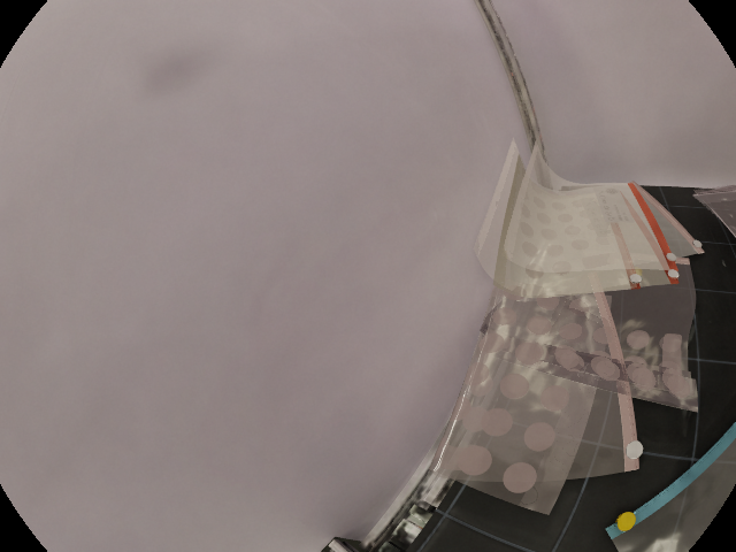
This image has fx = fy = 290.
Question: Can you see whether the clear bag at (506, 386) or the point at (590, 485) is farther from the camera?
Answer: The clear bag at (506, 386) is more distant.

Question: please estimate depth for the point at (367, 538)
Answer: It's roughly 222 millimetres from the lens.

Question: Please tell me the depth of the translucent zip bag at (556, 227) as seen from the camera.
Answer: I'd estimate 389 millimetres.

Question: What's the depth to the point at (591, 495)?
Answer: I'd estimate 141 millimetres.

